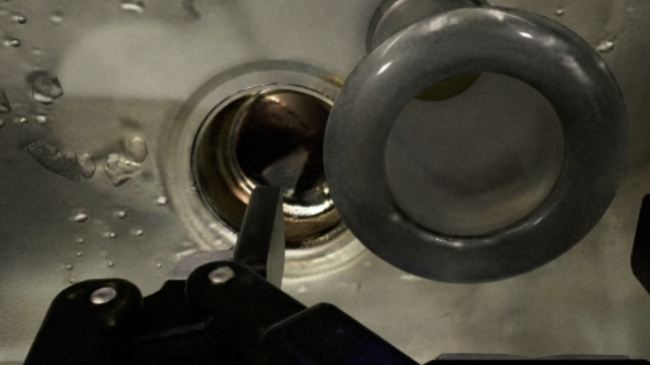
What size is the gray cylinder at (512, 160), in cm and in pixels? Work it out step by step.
True size ≈ 8.2 cm
Edge pixels: (342, 87), (611, 202)
Size in pixels = √((611 - 342)² + (202 - 87)²) = 293 px
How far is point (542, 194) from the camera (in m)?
0.192
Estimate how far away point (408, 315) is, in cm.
35.8
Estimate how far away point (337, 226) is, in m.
0.351
